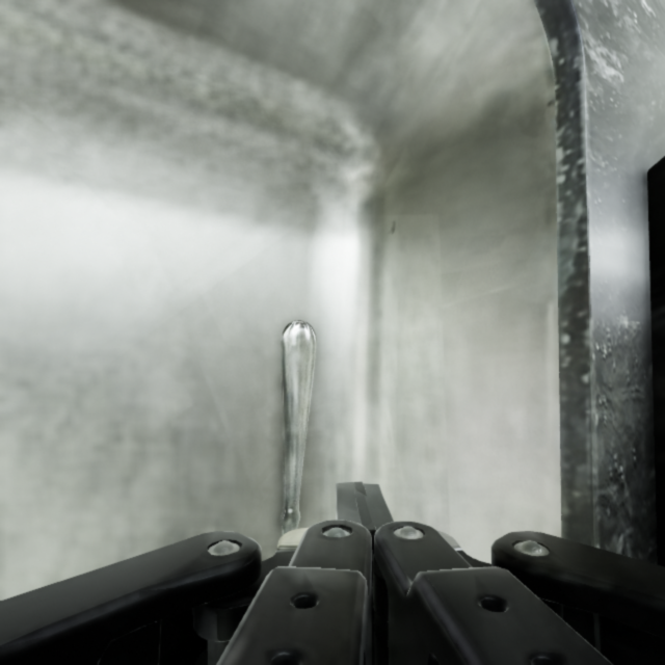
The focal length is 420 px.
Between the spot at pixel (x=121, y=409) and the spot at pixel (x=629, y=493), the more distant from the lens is the spot at pixel (x=121, y=409).
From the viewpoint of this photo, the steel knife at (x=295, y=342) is 24 cm away.
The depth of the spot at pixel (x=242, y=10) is 18 cm.
